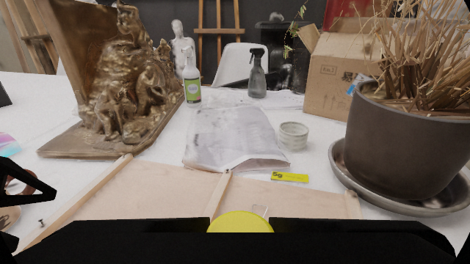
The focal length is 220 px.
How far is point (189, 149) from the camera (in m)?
0.61
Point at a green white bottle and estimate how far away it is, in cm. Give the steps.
Position in the image: (193, 77)
Endpoints: (189, 57), (193, 107)
Apparent size = √((193 - 189)² + (107 - 57)²) = 50 px
Real size ≈ 18.7 cm
Distance from the camera = focal length × real size / apparent size = 220 × 18.7 / 50 = 82.3 cm
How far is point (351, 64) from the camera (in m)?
0.69
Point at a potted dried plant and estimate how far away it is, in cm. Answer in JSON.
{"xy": [394, 122], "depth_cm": 38.6}
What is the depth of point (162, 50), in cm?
90.6
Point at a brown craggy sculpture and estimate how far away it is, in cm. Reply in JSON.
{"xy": [107, 106], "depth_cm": 60.1}
